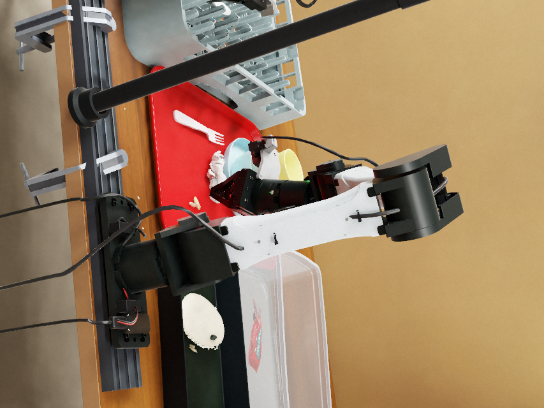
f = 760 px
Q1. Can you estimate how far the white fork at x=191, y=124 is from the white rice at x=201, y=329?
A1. 0.35 m

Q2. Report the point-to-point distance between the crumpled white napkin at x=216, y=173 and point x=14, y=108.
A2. 0.99 m

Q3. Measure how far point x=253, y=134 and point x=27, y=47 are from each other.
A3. 0.52 m

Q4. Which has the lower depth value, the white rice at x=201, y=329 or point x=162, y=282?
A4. Point x=162, y=282

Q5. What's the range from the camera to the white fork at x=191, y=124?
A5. 1.29 m

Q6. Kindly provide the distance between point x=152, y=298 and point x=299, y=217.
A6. 0.29 m

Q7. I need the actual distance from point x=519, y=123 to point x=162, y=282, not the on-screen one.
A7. 0.95 m

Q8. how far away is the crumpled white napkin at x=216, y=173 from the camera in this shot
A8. 1.31 m

